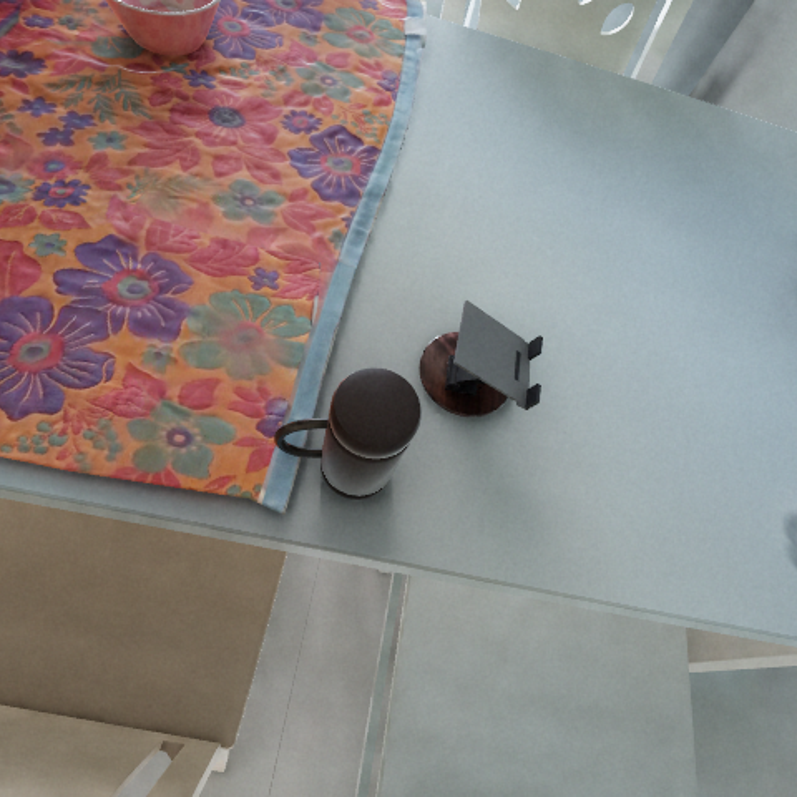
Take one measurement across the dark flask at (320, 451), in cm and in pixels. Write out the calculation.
True size ≈ 10.1 cm
Opposite edges: (274, 433), (389, 479)
Size in pixels = √((389 - 274)² + (479 - 433)²) = 124 px
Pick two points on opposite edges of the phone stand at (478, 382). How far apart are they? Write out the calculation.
True size ≈ 9.6 cm
Opposite edges: (462, 416), (505, 327)
Size in pixels = √((505 - 462)² + (416 - 327)²) = 99 px
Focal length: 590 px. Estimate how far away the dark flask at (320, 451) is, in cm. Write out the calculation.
Depth = focal length × true size / size in pixels = 590 × 10.1 / 124 = 48.1 cm
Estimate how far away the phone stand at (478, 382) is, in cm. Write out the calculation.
Depth = focal length × true size / size in pixels = 590 × 9.6 / 99 = 57.2 cm
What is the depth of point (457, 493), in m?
0.54
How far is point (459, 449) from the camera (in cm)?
56.0
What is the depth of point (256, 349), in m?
0.55
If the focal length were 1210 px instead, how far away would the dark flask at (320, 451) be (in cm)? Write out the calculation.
Depth = focal length × true size / size in pixels = 1210 × 10.1 / 124 = 98.6 cm
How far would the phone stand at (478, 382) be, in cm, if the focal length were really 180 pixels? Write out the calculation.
Depth = focal length × true size / size in pixels = 180 × 9.6 / 99 = 17.5 cm
